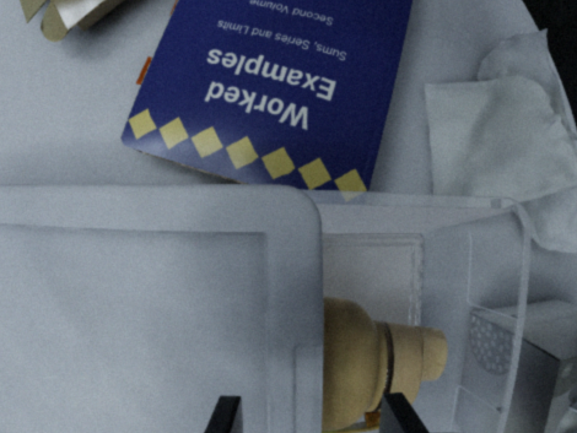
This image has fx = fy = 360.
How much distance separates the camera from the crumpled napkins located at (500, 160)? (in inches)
Roughly 10 inches
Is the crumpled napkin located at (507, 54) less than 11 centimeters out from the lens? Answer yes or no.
No
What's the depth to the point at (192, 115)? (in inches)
Roughly 10 inches
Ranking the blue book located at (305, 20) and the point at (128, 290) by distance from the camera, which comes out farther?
The blue book located at (305, 20)
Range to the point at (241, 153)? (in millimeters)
Roughly 242 millimeters
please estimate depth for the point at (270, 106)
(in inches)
Roughly 10 inches
